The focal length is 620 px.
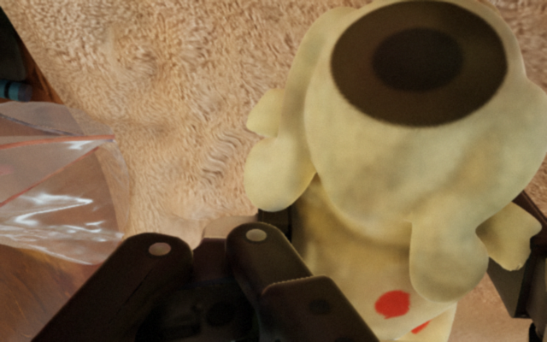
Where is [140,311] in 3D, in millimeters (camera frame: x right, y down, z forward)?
(-22, 23, 102)

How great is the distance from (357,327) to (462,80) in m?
0.045

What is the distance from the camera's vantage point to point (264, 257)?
0.114 metres

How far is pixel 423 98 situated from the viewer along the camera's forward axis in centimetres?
10.2

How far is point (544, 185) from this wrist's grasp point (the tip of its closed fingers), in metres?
0.111

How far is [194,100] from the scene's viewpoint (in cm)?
24.7

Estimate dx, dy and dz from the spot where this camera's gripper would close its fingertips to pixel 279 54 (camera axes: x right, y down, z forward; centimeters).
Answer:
(-2.7, -4.9, 5.5)

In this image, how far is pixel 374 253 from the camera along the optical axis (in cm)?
14.0

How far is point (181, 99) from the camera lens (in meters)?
0.247

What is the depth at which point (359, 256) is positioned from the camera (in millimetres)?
141

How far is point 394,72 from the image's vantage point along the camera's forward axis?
104 mm

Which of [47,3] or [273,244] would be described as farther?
[47,3]

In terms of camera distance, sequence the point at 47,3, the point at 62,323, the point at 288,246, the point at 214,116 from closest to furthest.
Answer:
the point at 62,323 → the point at 288,246 → the point at 47,3 → the point at 214,116

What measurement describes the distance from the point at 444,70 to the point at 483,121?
0.036 ft

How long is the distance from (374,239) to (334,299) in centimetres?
4.4

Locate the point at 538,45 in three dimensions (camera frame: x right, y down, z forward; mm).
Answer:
(87, -41, 203)

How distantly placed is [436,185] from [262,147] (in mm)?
38

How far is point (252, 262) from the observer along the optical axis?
0.370 ft

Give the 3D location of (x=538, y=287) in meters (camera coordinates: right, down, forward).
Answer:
(0.056, 0.025, 0.131)

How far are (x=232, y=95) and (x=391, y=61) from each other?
5.65 inches

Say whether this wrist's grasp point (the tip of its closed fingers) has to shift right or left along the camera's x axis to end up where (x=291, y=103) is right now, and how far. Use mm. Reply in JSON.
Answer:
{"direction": "left", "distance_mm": 26}

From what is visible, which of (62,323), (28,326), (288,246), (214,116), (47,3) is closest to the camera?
(62,323)

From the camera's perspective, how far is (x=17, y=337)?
0.467 metres

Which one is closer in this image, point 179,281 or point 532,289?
point 179,281

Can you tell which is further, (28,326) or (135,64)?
(28,326)

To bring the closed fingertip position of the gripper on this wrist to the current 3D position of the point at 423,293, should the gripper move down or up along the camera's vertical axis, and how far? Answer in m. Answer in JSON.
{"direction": "down", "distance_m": 0.018}
